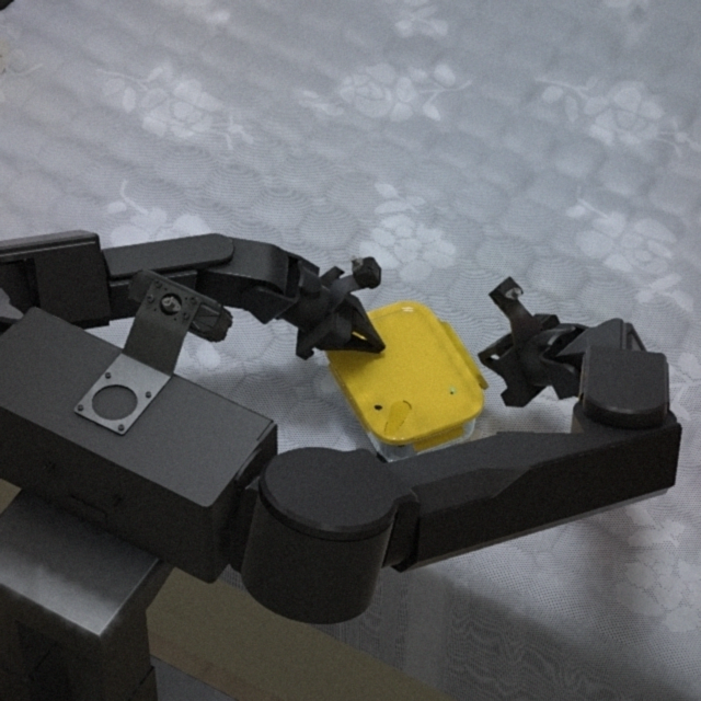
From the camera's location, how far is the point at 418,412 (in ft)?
8.097

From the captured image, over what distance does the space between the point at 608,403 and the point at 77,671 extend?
55.4cm

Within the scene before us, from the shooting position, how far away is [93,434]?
1.849 meters

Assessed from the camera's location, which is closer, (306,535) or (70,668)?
(306,535)

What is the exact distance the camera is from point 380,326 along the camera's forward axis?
100.37 inches

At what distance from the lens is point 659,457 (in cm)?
203.8

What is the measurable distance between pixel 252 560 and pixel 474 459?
0.234 m

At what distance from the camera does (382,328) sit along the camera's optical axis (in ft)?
8.361

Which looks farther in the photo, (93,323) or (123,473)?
(93,323)

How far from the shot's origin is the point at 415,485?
6.156 feet

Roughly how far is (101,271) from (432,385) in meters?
0.418

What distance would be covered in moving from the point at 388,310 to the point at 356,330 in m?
0.109

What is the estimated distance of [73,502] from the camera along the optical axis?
1.911 meters

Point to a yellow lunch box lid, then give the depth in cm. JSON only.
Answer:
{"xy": [420, 383], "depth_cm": 249.5}

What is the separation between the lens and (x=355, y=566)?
1810 millimetres

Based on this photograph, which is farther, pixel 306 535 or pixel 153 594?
pixel 153 594

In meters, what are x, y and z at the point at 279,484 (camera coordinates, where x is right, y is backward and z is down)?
(-0.060, -1.816, 0.114)

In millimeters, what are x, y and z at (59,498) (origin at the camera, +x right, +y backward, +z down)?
(-262, -1927, 133)
